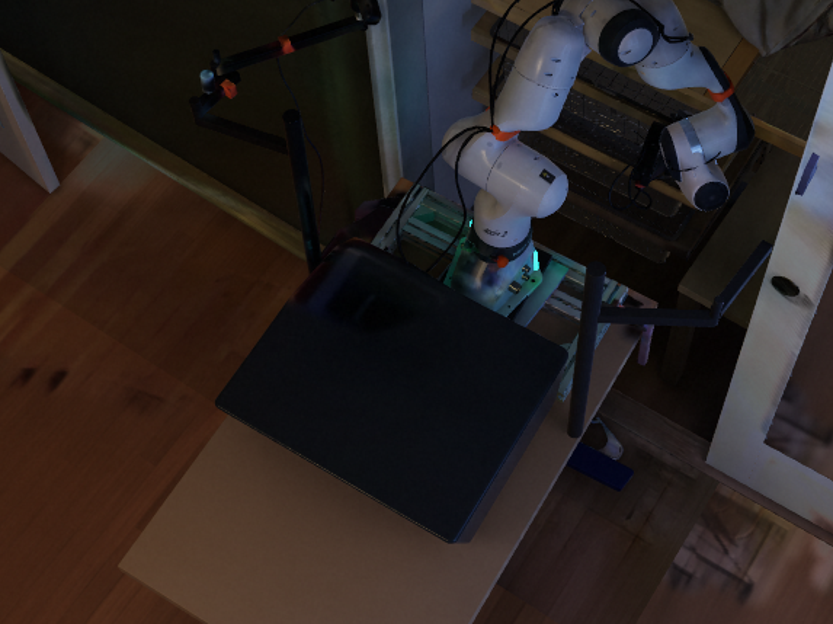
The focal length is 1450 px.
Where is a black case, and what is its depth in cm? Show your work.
Position in the image: (330, 362)
Opposite edges: (279, 312), (521, 455)
Apparent span = √((521 - 279)² + (455 - 312)²) = 281 px
True span ≈ 53.1 cm
Depth = focal length · true span / apparent span = 1450 · 53.1 / 281 = 274.0 cm
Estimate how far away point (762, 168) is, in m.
3.494
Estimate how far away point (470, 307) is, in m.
2.743
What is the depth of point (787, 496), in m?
3.489
